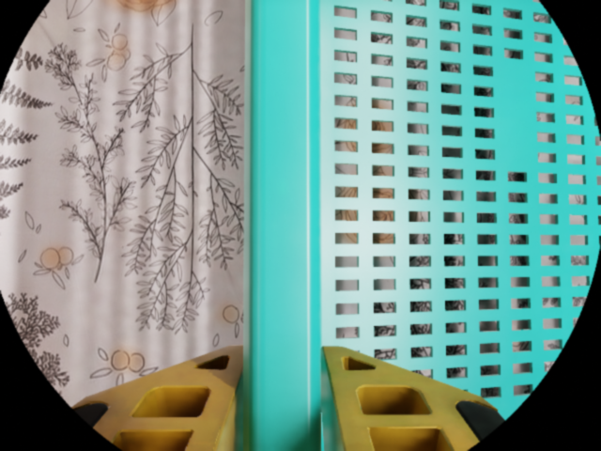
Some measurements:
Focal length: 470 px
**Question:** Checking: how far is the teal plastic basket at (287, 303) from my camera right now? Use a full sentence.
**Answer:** The estimated depth of the teal plastic basket at (287, 303) from the camera is 7.8 cm.

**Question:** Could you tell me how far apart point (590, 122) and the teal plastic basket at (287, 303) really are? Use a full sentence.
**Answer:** A straight line from point (590, 122) to the teal plastic basket at (287, 303) would be 20.9 cm long.

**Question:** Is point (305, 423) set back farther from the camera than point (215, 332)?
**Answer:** Nope

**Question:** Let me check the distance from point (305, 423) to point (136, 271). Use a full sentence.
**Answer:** Measured in 3D, the distance from point (305, 423) to point (136, 271) is 17.8 cm.

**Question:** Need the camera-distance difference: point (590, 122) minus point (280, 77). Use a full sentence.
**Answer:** The front-to-back separation from point (280, 77) back to point (590, 122) is 14.2 cm.

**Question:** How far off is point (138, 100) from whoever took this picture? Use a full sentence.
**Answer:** Point (138, 100) has a depth from the camera of 24.1 cm.

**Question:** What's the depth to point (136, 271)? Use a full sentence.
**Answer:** From the viewpoint of this photo, point (136, 271) is 23.5 cm away.

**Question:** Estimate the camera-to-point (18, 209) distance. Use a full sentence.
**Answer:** From where the picture was taken, point (18, 209) is about 23.7 cm away.

